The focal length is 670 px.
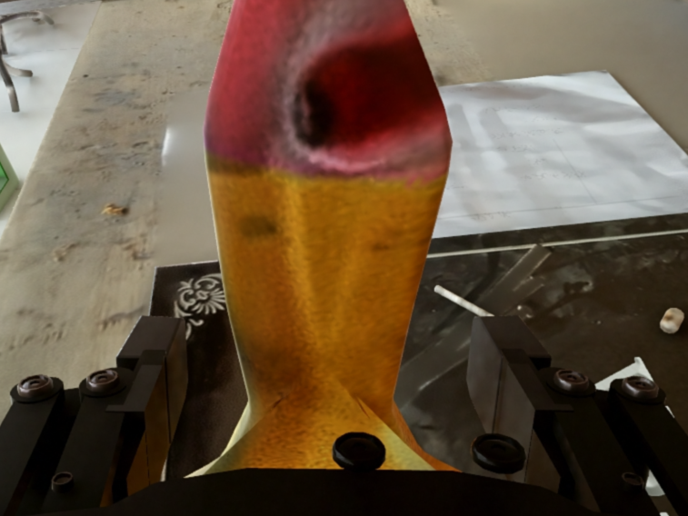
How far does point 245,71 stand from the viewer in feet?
0.299

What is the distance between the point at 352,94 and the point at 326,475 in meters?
0.049

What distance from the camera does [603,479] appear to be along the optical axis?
8.4 cm

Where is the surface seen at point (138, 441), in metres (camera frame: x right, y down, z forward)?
(-0.029, 0.026, 0.093)

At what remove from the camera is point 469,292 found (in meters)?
0.354

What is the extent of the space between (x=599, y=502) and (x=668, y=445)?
18 mm

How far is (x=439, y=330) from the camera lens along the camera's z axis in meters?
0.335

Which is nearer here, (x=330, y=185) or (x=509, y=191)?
(x=330, y=185)

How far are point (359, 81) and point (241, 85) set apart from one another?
0.017 m

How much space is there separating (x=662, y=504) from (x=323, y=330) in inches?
8.24

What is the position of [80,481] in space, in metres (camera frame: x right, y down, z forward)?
(-0.032, 0.027, 0.080)

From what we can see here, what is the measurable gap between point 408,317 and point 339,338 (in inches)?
0.52

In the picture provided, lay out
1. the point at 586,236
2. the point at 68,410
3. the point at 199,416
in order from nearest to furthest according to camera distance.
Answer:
the point at 68,410, the point at 199,416, the point at 586,236

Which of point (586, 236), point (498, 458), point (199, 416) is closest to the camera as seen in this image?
point (498, 458)

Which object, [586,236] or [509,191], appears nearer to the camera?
[586,236]

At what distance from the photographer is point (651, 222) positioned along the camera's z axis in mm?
394

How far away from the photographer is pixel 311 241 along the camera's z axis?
10.8cm

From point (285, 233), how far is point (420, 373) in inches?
8.69

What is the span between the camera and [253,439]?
0.143 meters

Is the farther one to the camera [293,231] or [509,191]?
[509,191]

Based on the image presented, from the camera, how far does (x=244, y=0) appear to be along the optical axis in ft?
0.281

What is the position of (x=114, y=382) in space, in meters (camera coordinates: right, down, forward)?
(-0.035, 0.019, 0.100)

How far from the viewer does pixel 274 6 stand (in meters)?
0.085
